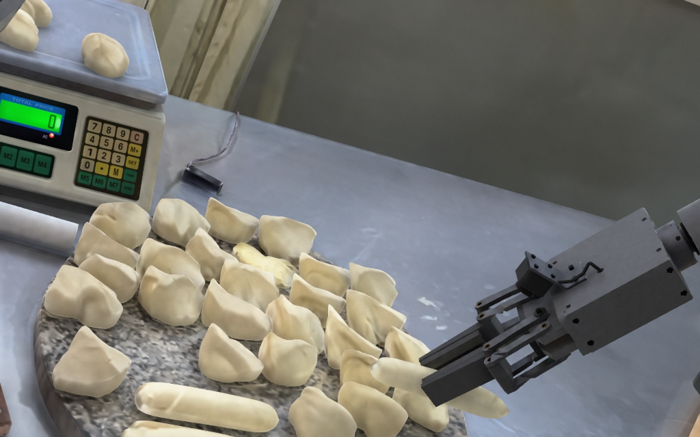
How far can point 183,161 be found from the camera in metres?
1.39

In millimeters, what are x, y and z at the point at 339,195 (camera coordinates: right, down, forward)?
(-13, -27, 1480)

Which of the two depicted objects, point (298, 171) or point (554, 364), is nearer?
point (554, 364)

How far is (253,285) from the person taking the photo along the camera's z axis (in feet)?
3.69

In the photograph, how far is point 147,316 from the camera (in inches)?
41.86

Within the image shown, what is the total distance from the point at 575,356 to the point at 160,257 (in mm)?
508

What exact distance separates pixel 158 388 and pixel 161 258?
17.9 centimetres

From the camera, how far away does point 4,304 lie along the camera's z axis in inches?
40.48

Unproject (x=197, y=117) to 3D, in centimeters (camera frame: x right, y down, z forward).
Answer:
(-18.6, -12.4, 151.2)

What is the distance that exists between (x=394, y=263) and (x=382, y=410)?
364mm

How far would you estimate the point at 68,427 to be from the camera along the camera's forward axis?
2.985 feet

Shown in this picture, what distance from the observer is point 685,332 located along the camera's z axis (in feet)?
5.04

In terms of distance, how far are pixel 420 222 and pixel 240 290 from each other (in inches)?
16.89

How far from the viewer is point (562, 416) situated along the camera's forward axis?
1.24 meters

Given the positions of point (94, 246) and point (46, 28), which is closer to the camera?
point (94, 246)

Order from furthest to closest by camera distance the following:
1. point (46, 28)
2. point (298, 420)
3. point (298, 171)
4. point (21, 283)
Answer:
1. point (298, 171)
2. point (46, 28)
3. point (21, 283)
4. point (298, 420)

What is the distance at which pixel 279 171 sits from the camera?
4.832ft
